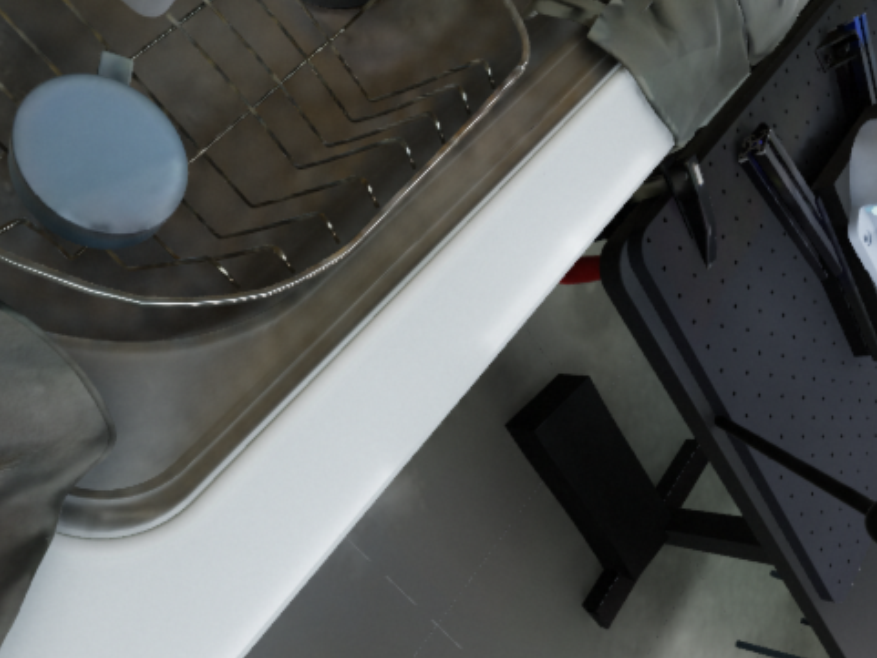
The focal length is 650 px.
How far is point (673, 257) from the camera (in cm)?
57.4
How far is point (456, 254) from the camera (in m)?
0.304
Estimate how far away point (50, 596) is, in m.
0.213
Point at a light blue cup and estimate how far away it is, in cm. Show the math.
Location: (68, 148)
Edges: (23, 205), (165, 115)
Size in the image = sqrt((165 - 23)**2 + (205 - 115)**2) = 168 px
Physical size ~ 7.9 cm
Distance from the camera = focal length * physical size / size in the image = 650 * 7.9 / 168 = 30.6 cm
